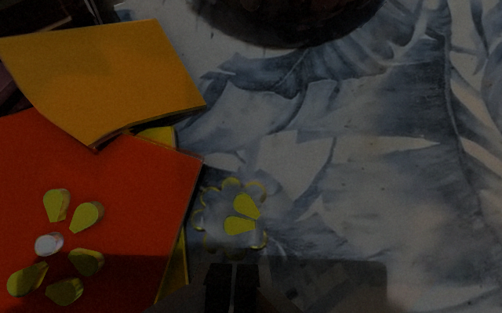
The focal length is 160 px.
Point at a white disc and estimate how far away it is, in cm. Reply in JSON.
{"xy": [45, 246], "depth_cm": 9.0}
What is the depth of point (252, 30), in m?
0.12
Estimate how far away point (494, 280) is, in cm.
10.8
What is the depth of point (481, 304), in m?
0.11
